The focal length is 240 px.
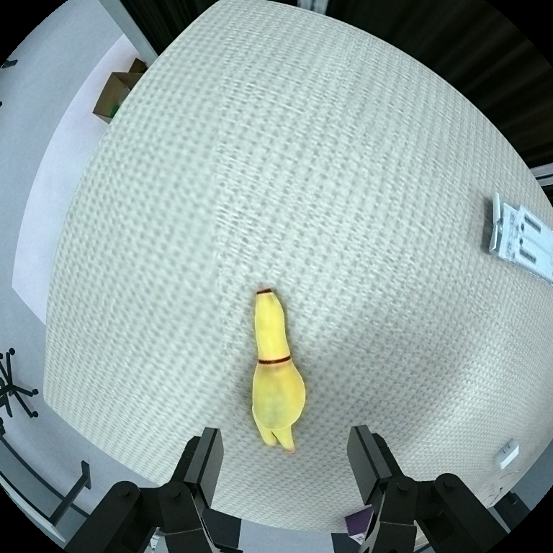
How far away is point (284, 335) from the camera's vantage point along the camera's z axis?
0.540 feet

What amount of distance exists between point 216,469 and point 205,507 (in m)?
0.021

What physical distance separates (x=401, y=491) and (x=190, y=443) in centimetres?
9.0

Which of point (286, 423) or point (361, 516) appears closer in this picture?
point (286, 423)

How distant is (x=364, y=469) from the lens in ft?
0.239

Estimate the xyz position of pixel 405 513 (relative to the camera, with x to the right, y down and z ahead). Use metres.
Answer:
(0.042, 0.076, 0.041)

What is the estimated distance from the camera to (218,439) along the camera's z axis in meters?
0.092

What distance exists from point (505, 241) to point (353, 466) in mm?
231

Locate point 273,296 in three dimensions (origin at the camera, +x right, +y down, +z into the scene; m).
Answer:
(-0.002, 0.013, 0.162)

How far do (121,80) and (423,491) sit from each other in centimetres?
119.0

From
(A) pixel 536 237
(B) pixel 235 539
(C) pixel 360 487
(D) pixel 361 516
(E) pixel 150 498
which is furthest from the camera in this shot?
(B) pixel 235 539

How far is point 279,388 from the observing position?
5.91 inches

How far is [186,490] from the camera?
55mm

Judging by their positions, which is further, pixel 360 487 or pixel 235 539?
pixel 235 539

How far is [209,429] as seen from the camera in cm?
9.3

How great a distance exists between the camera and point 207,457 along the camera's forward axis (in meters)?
0.075

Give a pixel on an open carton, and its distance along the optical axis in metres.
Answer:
[119,88], 0.587 metres

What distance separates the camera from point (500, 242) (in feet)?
0.497

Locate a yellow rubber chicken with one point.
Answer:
[268,403]

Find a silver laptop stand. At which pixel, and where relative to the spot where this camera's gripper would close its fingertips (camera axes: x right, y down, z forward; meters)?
(520,234), offset (0.244, -0.125, 0.052)
